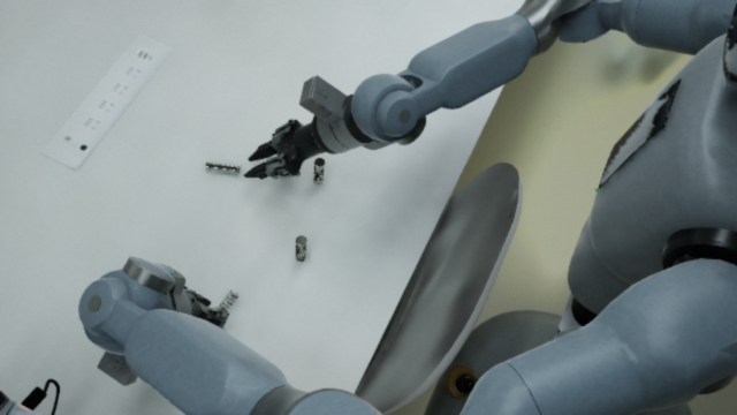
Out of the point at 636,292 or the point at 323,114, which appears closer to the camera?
the point at 636,292

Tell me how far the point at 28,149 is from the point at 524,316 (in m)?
1.071

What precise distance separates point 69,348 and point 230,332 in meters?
0.232

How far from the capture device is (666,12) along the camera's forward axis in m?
1.068

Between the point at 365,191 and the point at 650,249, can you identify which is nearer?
the point at 650,249

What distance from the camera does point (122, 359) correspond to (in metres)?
0.978

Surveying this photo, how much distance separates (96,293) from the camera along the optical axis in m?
0.890

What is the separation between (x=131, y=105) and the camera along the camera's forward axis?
142.2 centimetres

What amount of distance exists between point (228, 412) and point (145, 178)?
2.243ft

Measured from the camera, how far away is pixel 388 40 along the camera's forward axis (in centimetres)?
154.7

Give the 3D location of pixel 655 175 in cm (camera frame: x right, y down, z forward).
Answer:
(28.6, -3.2, 82.1)

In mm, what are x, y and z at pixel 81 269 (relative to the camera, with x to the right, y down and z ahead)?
(-440, 94, 1262)

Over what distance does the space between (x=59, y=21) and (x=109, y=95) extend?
0.656 ft

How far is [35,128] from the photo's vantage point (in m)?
1.381

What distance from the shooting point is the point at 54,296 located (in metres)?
1.236

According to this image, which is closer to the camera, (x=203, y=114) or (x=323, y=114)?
(x=323, y=114)

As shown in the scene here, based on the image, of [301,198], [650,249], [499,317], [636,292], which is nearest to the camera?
[636,292]

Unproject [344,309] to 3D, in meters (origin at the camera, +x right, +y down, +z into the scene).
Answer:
(-0.036, 0.157, 1.268)

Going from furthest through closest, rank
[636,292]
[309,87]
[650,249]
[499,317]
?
[499,317] > [309,87] > [650,249] > [636,292]

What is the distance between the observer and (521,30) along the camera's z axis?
1189 mm

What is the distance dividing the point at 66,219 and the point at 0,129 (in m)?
0.214

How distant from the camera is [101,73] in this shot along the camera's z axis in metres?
1.451

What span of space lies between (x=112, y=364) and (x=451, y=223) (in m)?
0.586
